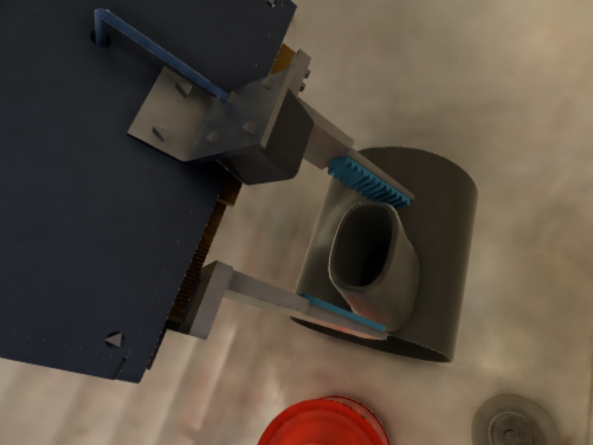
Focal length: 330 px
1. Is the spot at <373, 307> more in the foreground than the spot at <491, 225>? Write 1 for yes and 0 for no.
1
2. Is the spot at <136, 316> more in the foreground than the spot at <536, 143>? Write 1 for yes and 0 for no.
1
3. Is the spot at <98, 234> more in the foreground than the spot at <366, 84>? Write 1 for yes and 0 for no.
1
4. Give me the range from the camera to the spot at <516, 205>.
Its depth is about 32.3 centimeters.
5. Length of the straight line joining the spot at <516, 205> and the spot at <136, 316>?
About 35.7 centimeters.
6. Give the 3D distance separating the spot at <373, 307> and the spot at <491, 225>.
The distance is about 24.3 centimeters.
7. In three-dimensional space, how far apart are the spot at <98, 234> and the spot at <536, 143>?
It's about 31.9 centimeters.
